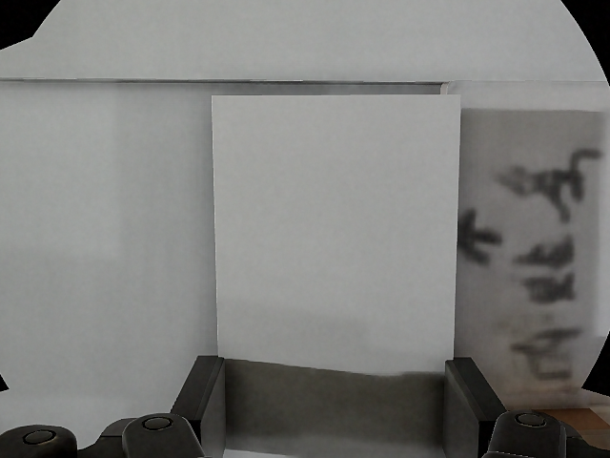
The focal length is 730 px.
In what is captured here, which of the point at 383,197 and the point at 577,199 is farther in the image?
the point at 577,199

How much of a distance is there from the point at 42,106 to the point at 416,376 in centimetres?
11.0

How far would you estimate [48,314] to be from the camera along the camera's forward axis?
0.614 ft

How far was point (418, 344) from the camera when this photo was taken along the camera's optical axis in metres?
0.17

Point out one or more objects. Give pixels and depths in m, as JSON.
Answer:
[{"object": "white trim strip", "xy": [332, 246], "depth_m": 0.163}]

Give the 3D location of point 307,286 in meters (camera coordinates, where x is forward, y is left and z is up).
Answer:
(0.164, -0.001, -0.013)

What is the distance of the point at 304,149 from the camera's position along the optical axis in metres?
0.16

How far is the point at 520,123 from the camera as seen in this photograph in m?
0.19

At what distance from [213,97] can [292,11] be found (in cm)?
3.5

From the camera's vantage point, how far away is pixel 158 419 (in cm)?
12.8

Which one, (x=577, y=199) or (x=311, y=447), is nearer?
(x=311, y=447)

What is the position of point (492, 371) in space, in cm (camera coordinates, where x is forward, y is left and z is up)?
(19.8, -5.1, -3.9)

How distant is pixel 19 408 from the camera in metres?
0.19

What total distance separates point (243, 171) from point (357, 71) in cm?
4.2

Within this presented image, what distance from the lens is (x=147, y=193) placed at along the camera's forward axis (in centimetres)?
18.4

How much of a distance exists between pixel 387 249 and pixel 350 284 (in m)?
0.01

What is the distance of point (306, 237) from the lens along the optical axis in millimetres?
163
